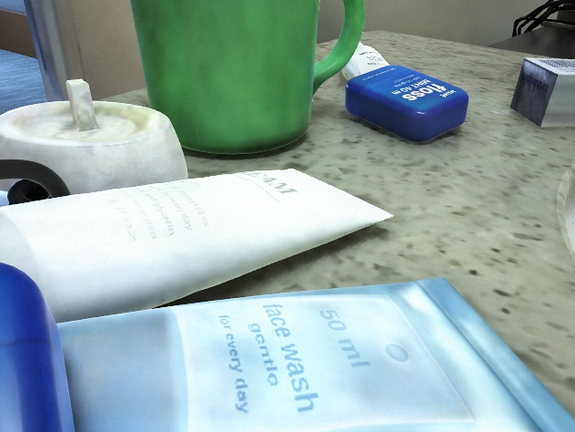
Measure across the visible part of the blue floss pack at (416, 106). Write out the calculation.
Real span ≈ 5.9 cm
Opposite edges: (347, 81), (462, 124)
Span in the image = sqrt((462 - 347)^2 + (124 - 81)^2) = 123 px
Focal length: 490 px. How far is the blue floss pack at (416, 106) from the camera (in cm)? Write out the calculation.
Distance = focal length * real span / span in the image = 490 * 5.9 / 123 = 23.5 cm
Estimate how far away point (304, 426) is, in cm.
7.2
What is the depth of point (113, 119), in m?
0.16
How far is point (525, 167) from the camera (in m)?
0.21
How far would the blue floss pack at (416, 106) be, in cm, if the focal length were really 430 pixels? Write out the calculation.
Distance = focal length * real span / span in the image = 430 * 5.9 / 123 = 20.6 cm
